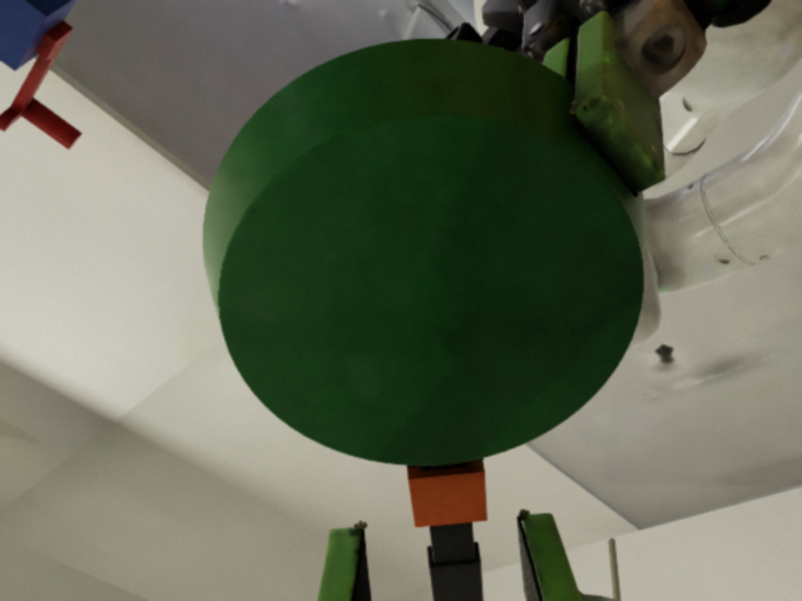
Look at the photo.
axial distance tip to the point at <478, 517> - 1.4 inches
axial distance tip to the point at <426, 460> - 0.3 inches
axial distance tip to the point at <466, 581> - 2.2 inches
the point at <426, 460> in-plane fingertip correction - left by 0.2 inches, then up by 0.9 inches
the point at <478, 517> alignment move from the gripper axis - right by 0.5 inches, then down by 0.5 inches
